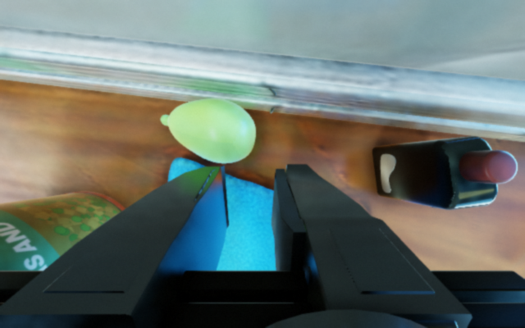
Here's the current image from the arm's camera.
will need to grip the lime-green toy @ (x=212, y=129), how wide is it
Measure in cm. No need to be exact.
=> 4 centimetres
